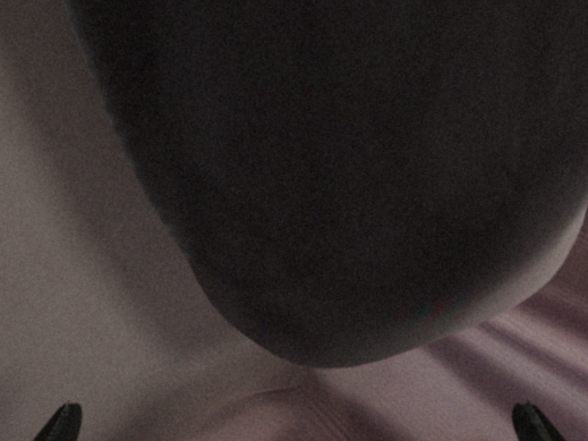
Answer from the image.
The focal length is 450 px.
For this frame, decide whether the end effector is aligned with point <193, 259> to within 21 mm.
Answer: no
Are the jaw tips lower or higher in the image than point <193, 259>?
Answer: lower
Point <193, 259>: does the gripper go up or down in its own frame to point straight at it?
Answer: down
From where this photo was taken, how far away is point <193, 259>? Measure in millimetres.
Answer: 162 mm
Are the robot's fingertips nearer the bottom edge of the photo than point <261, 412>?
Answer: no
